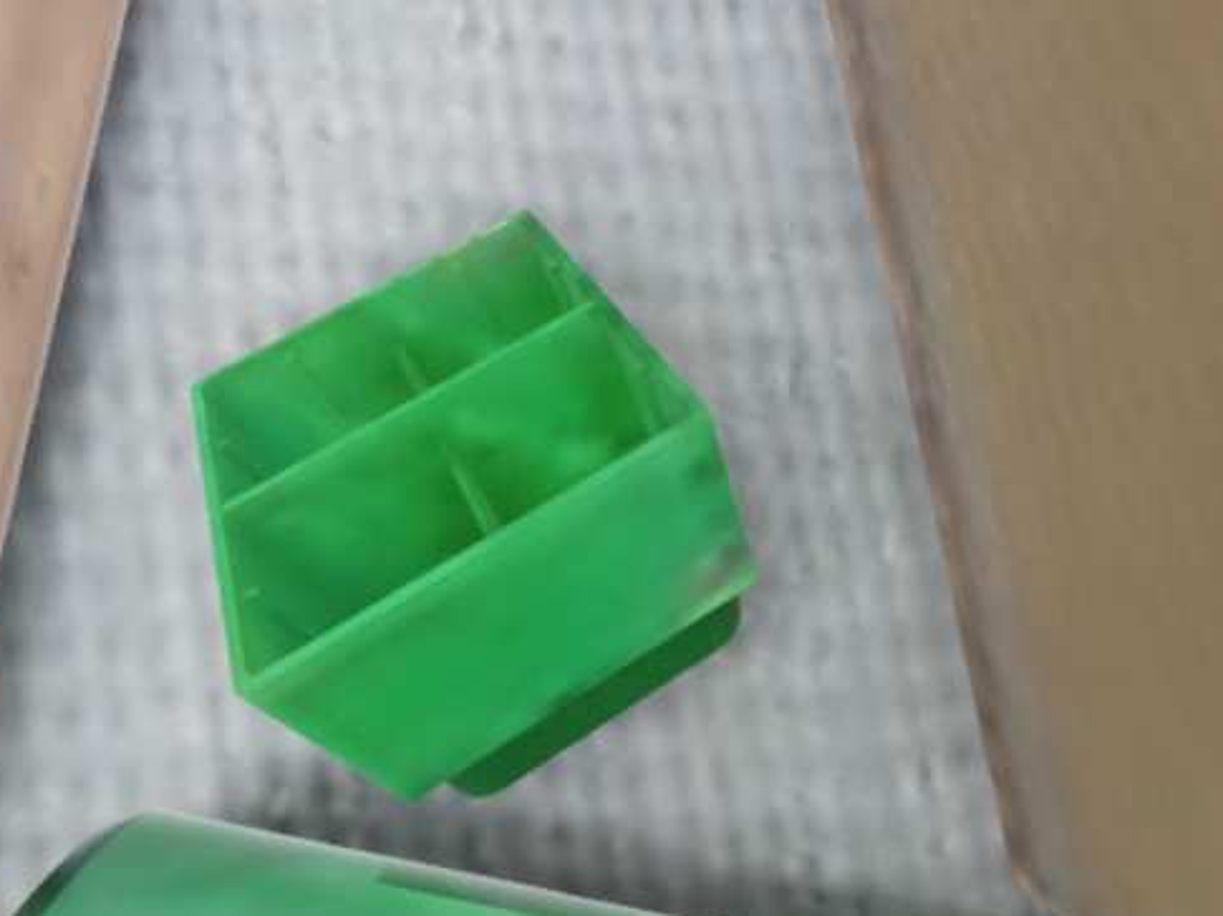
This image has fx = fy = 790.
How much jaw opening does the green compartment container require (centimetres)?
6.2
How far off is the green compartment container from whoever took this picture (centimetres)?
9.4
